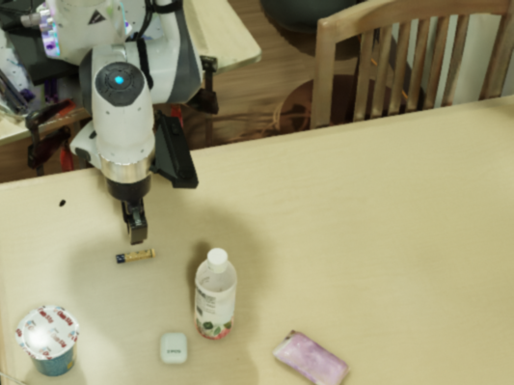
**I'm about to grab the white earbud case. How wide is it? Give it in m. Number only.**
0.04

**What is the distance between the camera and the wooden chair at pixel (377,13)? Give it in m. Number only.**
1.88

